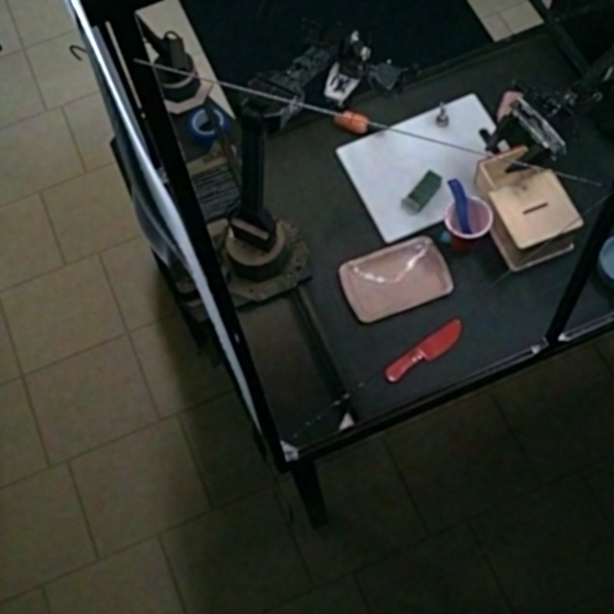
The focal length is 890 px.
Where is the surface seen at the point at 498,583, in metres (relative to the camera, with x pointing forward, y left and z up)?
(2.387, -0.513, -0.741)

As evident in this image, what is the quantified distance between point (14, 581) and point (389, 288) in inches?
54.92

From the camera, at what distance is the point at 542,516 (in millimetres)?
2451

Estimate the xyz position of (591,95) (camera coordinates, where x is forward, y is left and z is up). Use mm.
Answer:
(1772, -566, 421)

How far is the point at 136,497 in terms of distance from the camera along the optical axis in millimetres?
2558

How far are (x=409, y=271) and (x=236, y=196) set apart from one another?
0.440 metres

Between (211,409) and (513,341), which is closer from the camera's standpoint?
(513,341)

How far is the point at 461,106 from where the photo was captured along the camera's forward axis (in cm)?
210.7

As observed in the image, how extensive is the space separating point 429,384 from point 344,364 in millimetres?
180

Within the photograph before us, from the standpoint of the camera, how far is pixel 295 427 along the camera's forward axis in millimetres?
1820

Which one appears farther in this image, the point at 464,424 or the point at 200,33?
the point at 200,33

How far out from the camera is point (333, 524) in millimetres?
2485

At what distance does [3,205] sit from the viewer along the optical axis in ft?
9.864

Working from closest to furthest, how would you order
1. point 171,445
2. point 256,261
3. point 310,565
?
point 256,261 → point 310,565 → point 171,445

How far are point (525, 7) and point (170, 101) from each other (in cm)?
163.0

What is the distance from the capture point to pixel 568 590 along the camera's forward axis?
7.767 feet

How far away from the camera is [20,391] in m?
2.721
